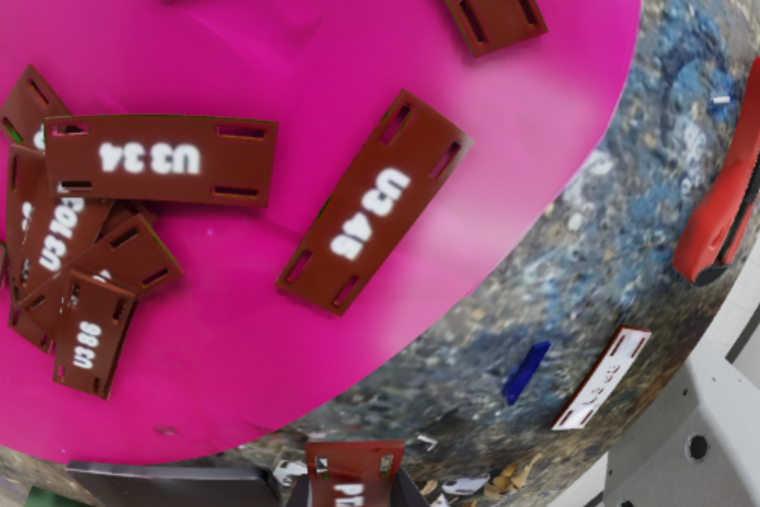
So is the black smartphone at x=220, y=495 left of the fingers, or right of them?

Left

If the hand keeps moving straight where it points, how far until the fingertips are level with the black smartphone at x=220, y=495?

63 millimetres

